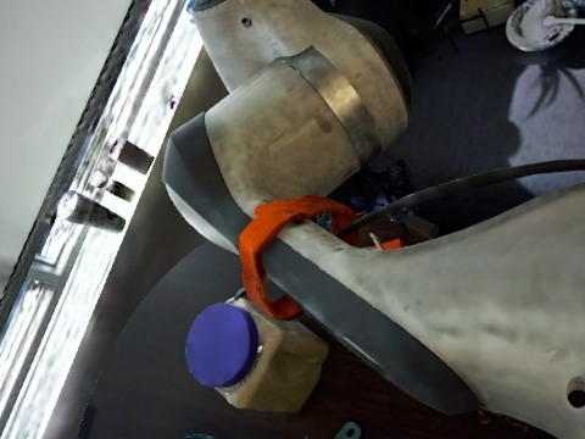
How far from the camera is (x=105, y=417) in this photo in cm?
84.6

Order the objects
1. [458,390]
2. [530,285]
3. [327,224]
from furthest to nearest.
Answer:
[327,224] > [458,390] > [530,285]

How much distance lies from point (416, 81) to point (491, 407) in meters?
1.398

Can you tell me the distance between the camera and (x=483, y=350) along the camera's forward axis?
0.626ft

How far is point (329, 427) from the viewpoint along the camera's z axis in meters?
0.635

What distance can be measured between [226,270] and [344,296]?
0.597 meters

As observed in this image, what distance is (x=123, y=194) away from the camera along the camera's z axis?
1280mm

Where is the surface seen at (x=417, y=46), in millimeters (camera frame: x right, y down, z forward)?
(371, -512, 1547)

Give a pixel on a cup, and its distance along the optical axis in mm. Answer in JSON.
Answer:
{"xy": [101, 218], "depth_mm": 1228}

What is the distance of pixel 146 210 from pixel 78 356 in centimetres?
38.6

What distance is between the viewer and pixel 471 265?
7.86 inches

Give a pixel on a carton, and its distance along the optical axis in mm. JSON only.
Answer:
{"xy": [140, 160], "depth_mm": 1293}

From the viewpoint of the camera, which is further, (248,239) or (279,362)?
(279,362)

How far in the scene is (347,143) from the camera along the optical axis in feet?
1.073

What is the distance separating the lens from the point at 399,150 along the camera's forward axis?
1.470 meters

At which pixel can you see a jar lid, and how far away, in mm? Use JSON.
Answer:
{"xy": [229, 354], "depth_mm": 563}

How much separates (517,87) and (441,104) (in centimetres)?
19.1

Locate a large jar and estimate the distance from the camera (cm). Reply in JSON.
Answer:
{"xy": [276, 370], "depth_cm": 59.7}

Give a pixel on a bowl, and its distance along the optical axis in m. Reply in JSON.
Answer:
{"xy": [534, 37], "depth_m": 1.355}

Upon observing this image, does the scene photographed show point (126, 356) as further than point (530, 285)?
Yes

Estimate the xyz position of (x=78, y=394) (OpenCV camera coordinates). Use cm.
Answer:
(-51.6, 42.2, 125.7)

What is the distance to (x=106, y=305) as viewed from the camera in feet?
4.198
